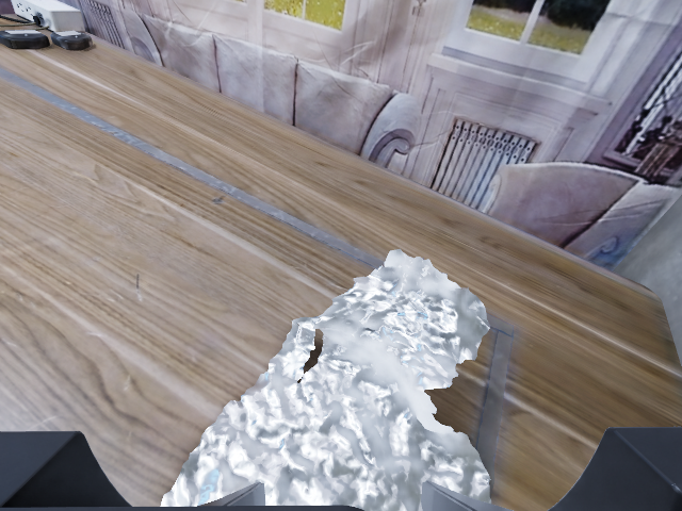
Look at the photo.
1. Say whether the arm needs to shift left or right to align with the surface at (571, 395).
Right.
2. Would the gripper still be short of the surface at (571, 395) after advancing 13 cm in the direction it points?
Yes.
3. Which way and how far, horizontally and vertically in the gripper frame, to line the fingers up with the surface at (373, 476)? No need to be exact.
2 cm to the right; 11 cm down.
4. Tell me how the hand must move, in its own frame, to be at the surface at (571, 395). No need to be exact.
25 cm to the right; 12 cm down; 21 cm forward.
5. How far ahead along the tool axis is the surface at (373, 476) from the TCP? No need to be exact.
10 cm.
